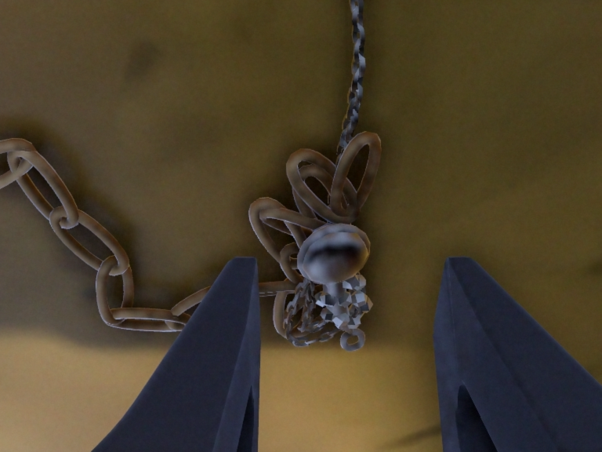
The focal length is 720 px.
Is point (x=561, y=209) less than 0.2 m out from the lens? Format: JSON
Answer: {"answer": true}
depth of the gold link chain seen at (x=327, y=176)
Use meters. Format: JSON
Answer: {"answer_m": 0.089}
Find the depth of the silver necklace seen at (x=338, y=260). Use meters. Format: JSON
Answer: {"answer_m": 0.091}
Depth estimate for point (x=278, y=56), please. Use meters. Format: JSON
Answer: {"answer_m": 0.081}
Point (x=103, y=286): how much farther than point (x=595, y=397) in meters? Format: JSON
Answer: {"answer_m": 0.042}
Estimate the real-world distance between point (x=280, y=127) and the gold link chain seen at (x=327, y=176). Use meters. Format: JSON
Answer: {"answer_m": 0.008}
